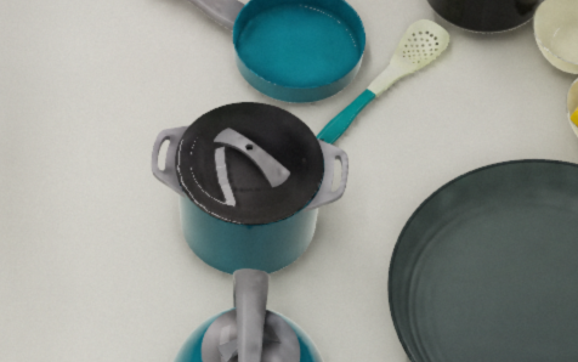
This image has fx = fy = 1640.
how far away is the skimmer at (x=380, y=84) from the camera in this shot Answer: 1.39m.
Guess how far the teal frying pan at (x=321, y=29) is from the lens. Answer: 1.43m.
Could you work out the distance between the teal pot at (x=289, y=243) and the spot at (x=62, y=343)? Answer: 0.19m.
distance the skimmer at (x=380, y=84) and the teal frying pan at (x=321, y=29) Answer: 0.08m.
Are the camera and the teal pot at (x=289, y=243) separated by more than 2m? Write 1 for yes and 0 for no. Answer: 0
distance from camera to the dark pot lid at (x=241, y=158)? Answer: 1.23m.
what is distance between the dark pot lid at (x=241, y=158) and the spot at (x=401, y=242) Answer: 0.14m.
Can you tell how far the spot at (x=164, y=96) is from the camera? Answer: 1.38m.
